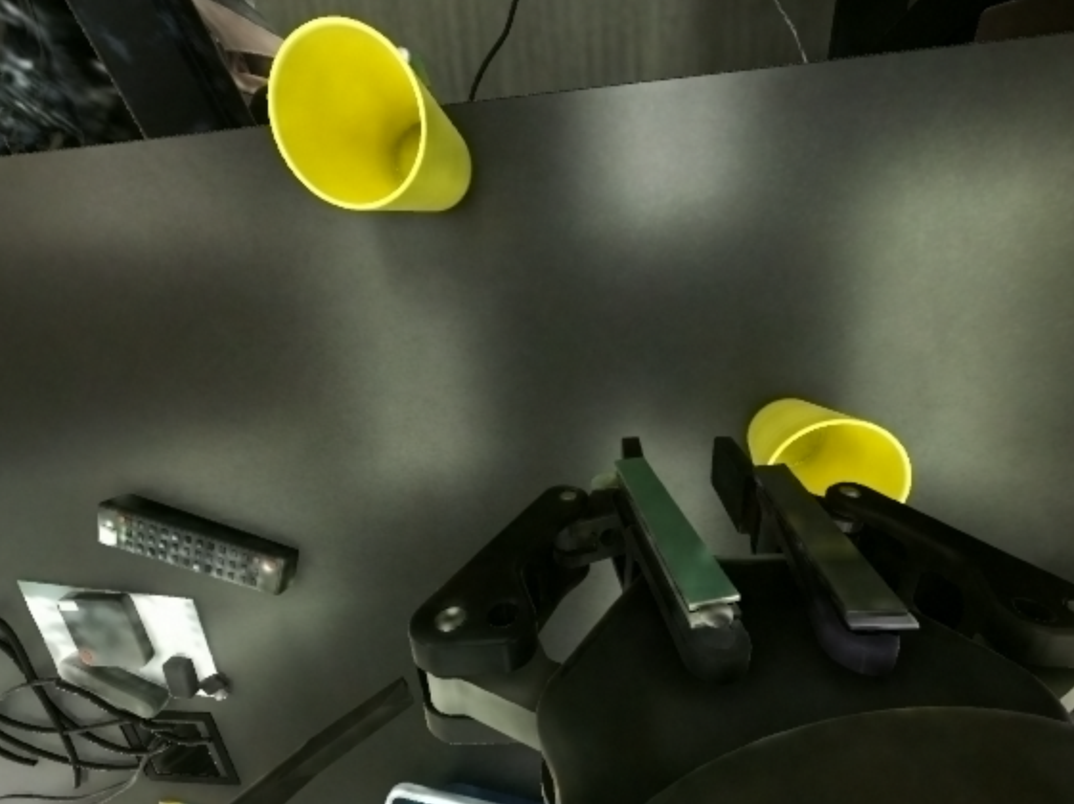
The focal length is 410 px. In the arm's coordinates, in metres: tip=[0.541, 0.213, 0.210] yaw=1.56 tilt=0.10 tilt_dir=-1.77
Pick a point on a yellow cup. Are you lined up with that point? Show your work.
Yellow cup: at (347, 133)
Spot straight below the gripper: (658, 382)
Gap right in the picture: about -0.186 m
Gap up in the picture: about 0.154 m
Picture right, in the arm's axes = (cos(yaw), sin(yaw)) = (cos(1.56), sin(1.56)) = (0.011, 1.000)
Picture up, in the arm's axes = (-sin(yaw), cos(yaw)) = (-1.000, 0.011)
Move = gap right * picture right + gap up * picture up = -0.186 * (0.011, 1.000) + 0.154 * (-1.000, 0.011) = (-0.156, -0.184) m
New position = tip + move = (0.541, 0.213) + (-0.156, -0.184) = (0.385, 0.029) m
Length of the move = sqrt((-0.156)^2 + (-0.184)^2) = 0.241 m
Lined up (within 0.02 m)? 0.241 >= 0.02, so no
